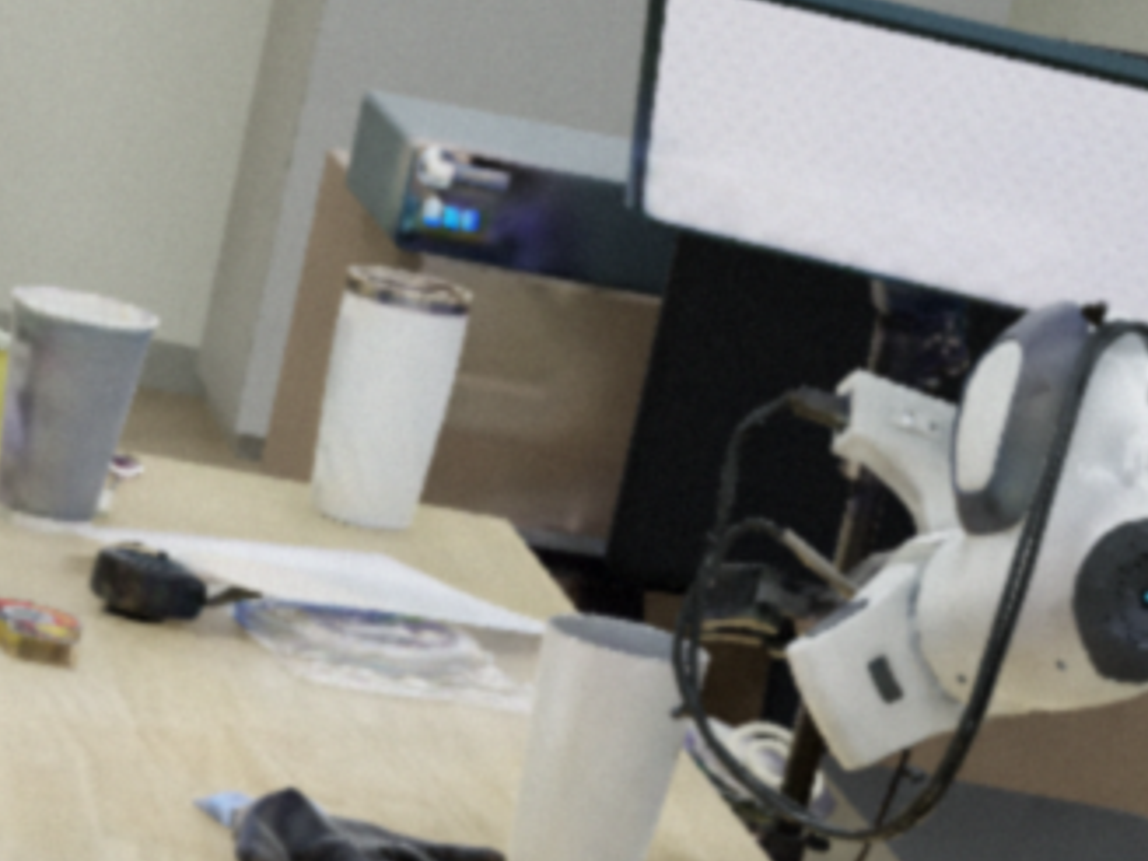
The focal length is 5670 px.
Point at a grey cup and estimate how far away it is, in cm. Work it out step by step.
Location: (82, 362)
Edge pixels: (39, 531), (86, 294)
Size in pixels = sqrt((86 - 39)^2 + (531 - 294)^2) = 242 px
True size ≈ 15.5 cm
Distance from the camera = focal length * true size / size in pixels = 5670 * 15.5 / 242 = 363.2 cm
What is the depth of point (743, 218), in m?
3.175
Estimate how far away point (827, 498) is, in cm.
433.9
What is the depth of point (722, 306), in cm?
425.7
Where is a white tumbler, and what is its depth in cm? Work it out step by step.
Location: (383, 456)
Edge pixels: (354, 524), (407, 298)
Size in pixels = sqrt((407 - 354)^2 + (524 - 298)^2) = 232 px
True size ≈ 15.2 cm
Distance from the camera = focal length * true size / size in pixels = 5670 * 15.2 / 232 = 371.5 cm
